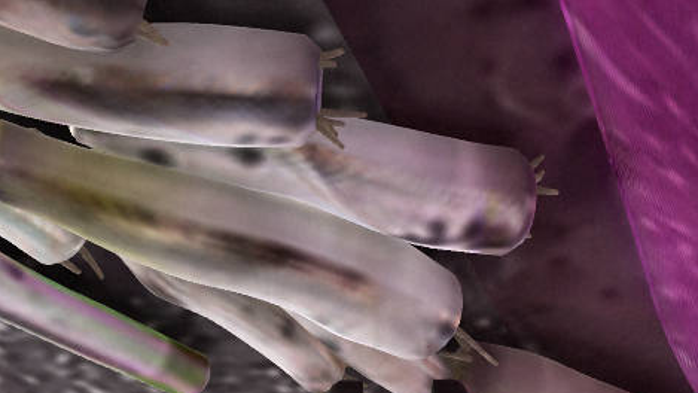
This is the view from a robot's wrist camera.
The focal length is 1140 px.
The spot at pixel x=192, y=85 and the spot at pixel x=49, y=232: which of them is farther from the lens?
[A] the spot at pixel x=192, y=85
[B] the spot at pixel x=49, y=232
-> B
Need the farther of the spot at pixel x=115, y=362 and the spot at pixel x=670, y=29 from the camera.
[A] the spot at pixel x=115, y=362
[B] the spot at pixel x=670, y=29
-> A
Checking: how far is the white stalk at x=101, y=331 from my camera right now?
[A] 0.103 m
[B] 0.250 m
[C] 0.160 m
-> C
How distant is the white stalk at x=101, y=331 from the spot at pixel x=671, y=43?
[A] 0.047 m
[B] 0.012 m
[C] 0.094 m
[D] 0.024 m
-> C
What's the camera depth reading for the spot at pixel x=252, y=256?
[A] 0.131 m
[B] 0.067 m
[C] 0.035 m
-> A
Give me the depth of the spot at pixel x=671, y=43.
[A] 0.158 m
[B] 0.059 m
[C] 0.096 m
-> C
Tell me the distance from the viewpoint to the spot at pixel x=423, y=372.
[A] 0.164 m
[B] 0.345 m
-> A
